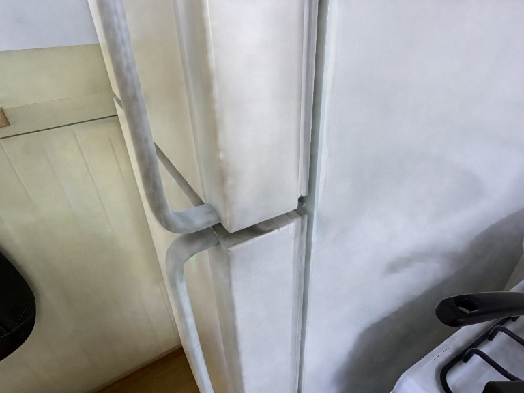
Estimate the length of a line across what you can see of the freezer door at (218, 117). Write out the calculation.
Physical span ≈ 13.9 cm
Endpoints: (125, 117), (311, 117)
Span in the image = 311 - 125 = 186 px
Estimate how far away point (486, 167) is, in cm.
41.6
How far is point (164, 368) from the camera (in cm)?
135.2
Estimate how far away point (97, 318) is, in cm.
111.9
